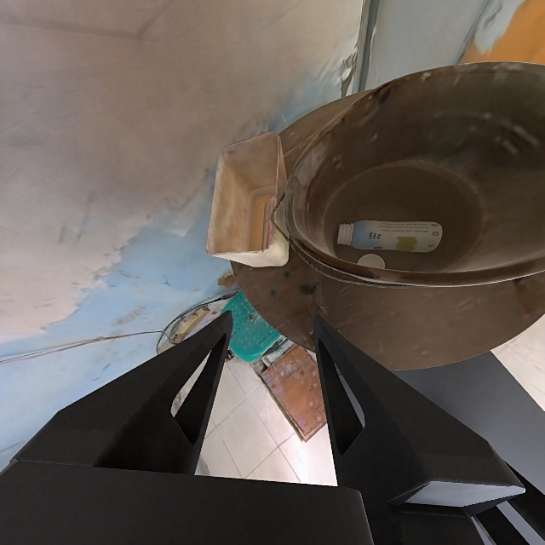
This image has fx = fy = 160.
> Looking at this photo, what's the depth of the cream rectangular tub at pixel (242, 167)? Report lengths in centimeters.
31.4 cm or so.
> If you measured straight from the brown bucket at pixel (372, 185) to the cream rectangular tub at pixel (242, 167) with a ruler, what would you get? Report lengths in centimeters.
Approximately 23.7 cm.
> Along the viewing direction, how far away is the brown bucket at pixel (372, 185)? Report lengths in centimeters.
Maybe 23.9 cm.
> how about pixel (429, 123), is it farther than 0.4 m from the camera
No.
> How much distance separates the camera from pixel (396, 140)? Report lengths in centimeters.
Approximately 21.5 cm.
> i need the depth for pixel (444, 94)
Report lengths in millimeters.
Pixel (444, 94) sits about 172 mm away.
